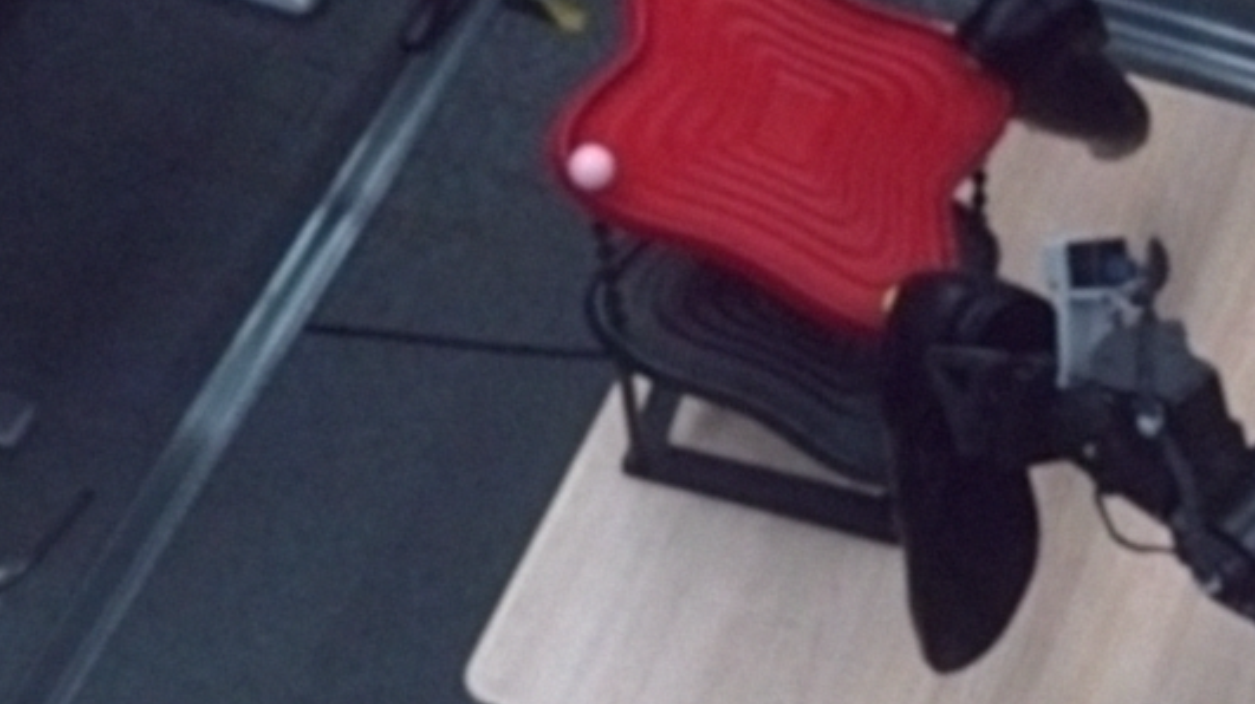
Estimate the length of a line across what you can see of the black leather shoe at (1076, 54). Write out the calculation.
Real size ≈ 9.0 cm
Opposite edges: (1014, 99), (1110, 31)
Size in the image = √((1110 - 1014)² + (99 - 31)²) = 118 px
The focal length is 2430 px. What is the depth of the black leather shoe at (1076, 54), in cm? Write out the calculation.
Depth = focal length × real size / size in the image = 2430 × 9.0 / 118 = 185.3 cm
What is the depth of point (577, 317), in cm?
300.8
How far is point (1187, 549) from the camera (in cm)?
137.5
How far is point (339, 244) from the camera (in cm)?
309.5
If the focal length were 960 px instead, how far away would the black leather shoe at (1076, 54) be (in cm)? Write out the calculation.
Depth = focal length × real size / size in the image = 960 × 9.0 / 118 = 73.2 cm
